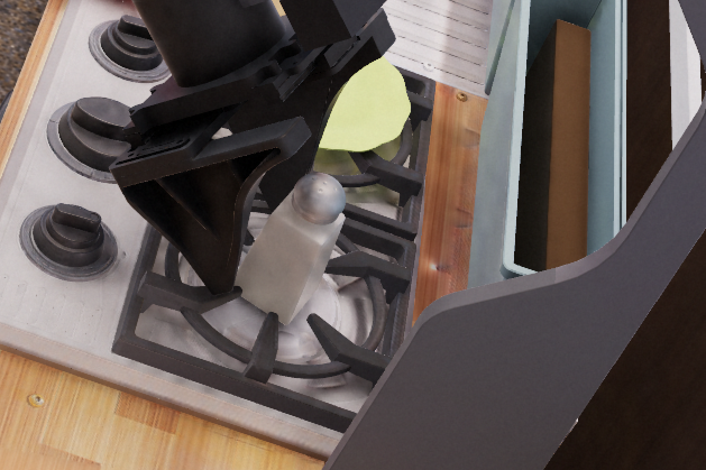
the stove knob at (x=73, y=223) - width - 3.5 cm
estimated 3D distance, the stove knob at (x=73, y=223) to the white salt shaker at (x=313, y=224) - 11.8 cm
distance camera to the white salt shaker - 95.2 cm
